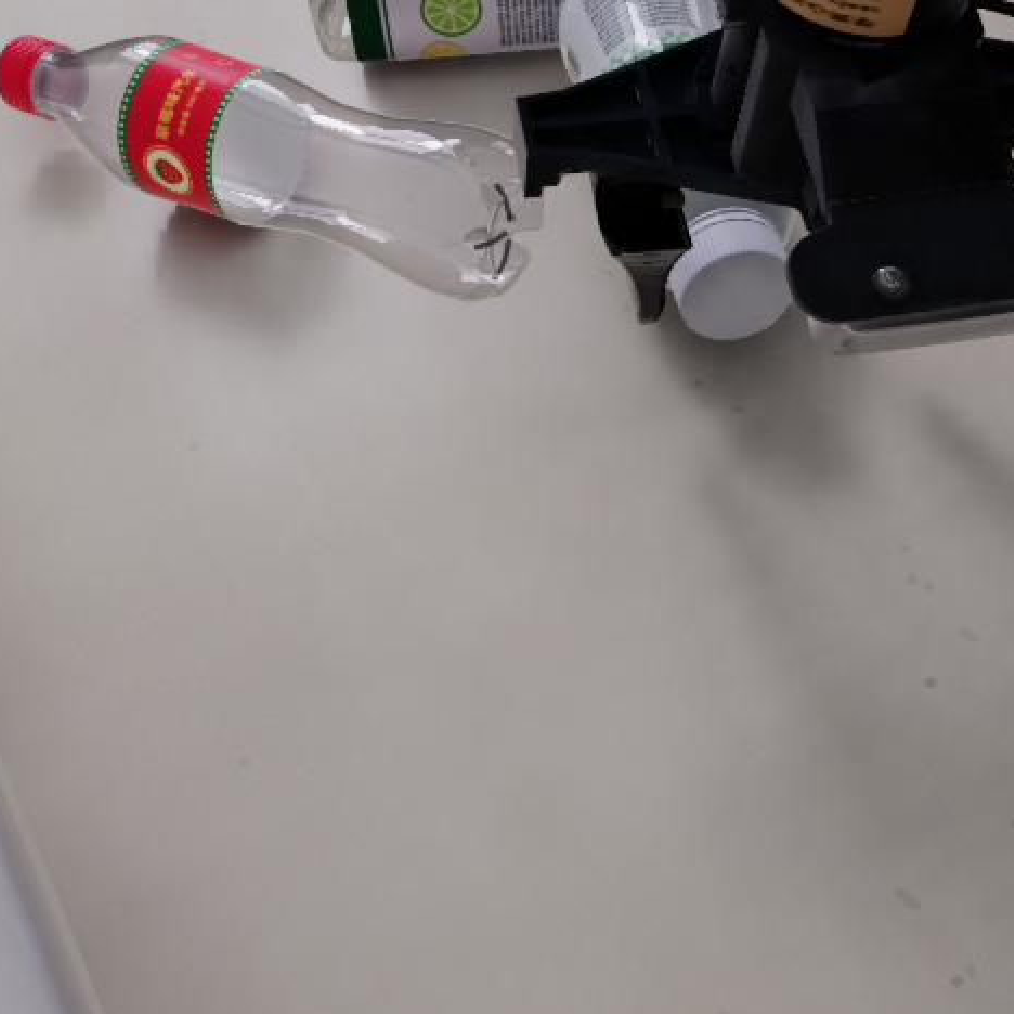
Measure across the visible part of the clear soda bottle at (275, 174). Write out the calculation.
Actual size ≈ 5.4 cm
Endpoints: (258, 227), (305, 84)
Size in the image = √((305 - 258)² + (227 - 84)²) = 151 px
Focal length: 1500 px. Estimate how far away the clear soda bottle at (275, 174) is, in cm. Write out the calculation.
Depth = focal length · actual size / size in the image = 1500 · 5.4 / 151 = 53.6 cm
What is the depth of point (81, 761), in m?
0.44
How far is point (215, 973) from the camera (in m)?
0.39
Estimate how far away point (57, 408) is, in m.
0.53
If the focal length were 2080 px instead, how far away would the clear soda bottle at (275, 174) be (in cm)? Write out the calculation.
Depth = focal length · actual size / size in the image = 2080 · 5.4 / 151 = 74.4 cm
